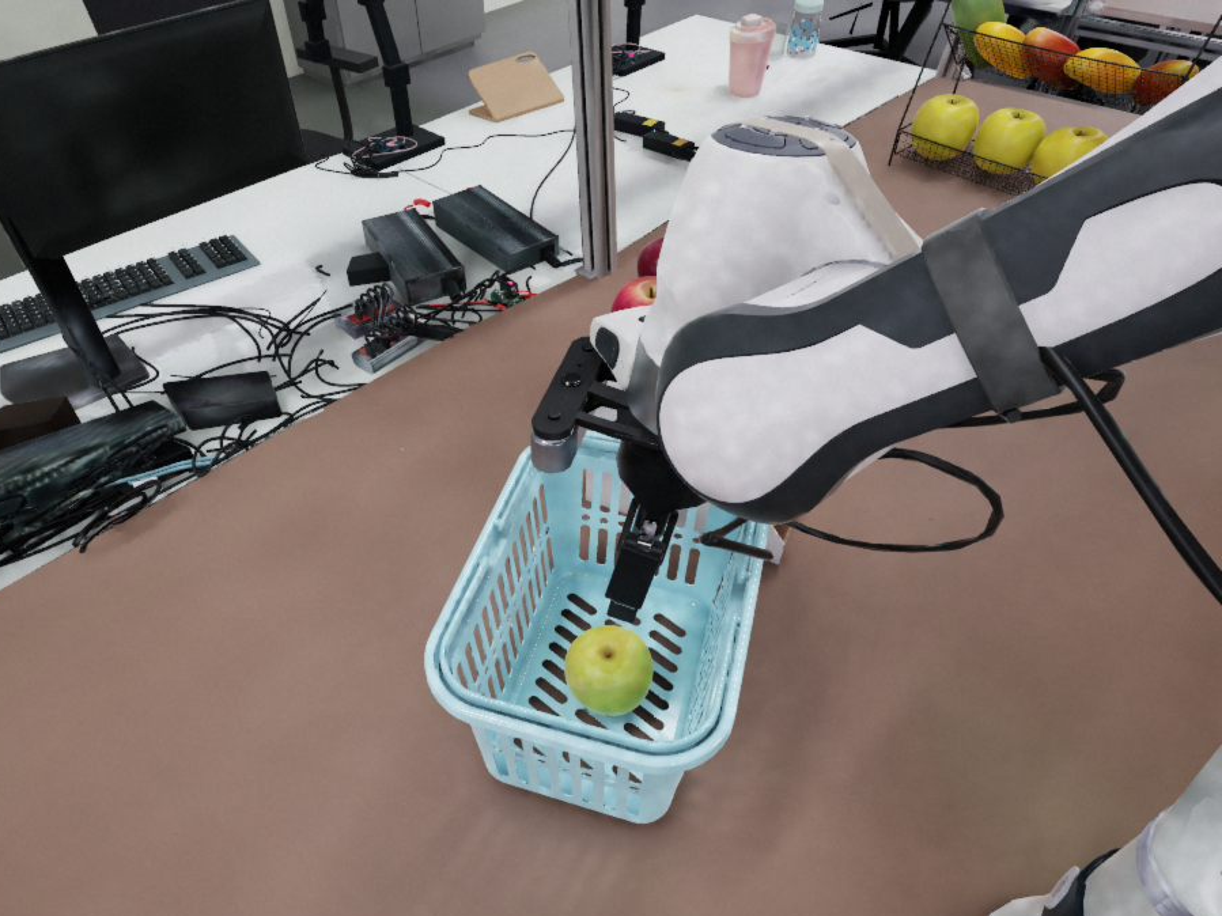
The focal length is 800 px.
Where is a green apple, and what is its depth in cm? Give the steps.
Location: (613, 673)
Edges: (608, 625), (608, 716)
Size in pixels = 716 − 625 = 91 px
Physical size ≈ 8.3 cm
Distance from the camera = focal length × physical size ÷ size in pixels = 800 × 8.3 ÷ 91 = 73.0 cm
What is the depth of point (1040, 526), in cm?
91.2
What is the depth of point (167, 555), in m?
0.938
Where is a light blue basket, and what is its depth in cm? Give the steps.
Location: (725, 620)
Edges: (466, 563), (737, 699)
Size in pixels = √((737 − 466)² + (699 − 563)²) = 303 px
Physical size ≈ 24.1 cm
Distance from the camera = focal length × physical size ÷ size in pixels = 800 × 24.1 ÷ 303 = 63.6 cm
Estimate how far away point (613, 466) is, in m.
0.773
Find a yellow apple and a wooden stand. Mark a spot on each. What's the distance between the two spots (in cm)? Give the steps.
Yellow apple: at (939, 116), depth ≈ 145.2 cm
Wooden stand: at (526, 87), depth ≈ 183.4 cm
Gap in the image plane ≈ 79.6 cm
Depth gap = 183.4 − 145.2 = 38.2 cm
Total distance = √(gap in the image plane² + depth gap²) = √(79.6² + 38.2²) = 88.3 cm
